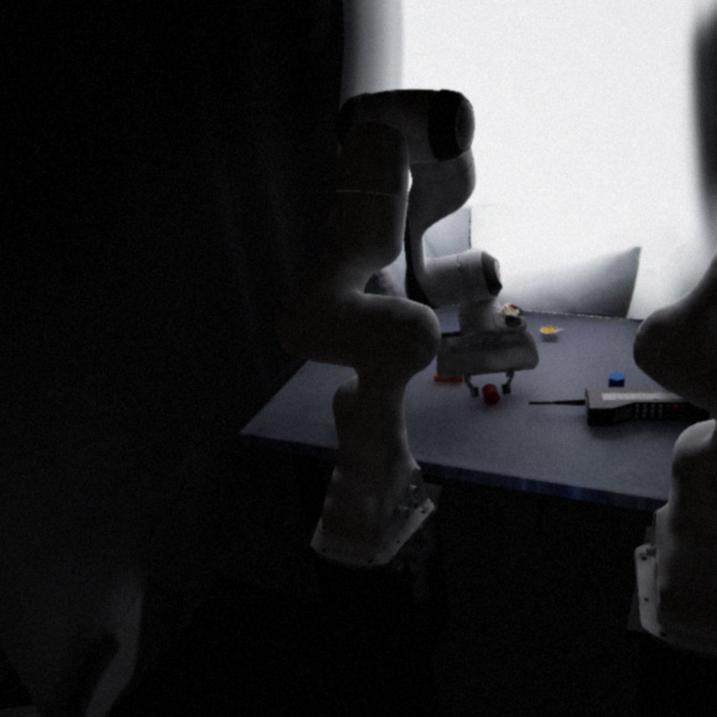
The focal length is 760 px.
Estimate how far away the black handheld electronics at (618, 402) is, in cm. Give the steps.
True span ≈ 7.1 cm
Endpoints: (618, 387), (619, 424)
Span in the image = sqrt((619 - 618)^2 + (424 - 387)^2) = 37 px
Depth = focal length * true span / span in the image = 760 * 7.1 / 37 = 145.8 cm
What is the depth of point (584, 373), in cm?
156.0
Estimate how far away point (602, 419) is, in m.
1.40
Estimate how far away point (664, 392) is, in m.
1.40
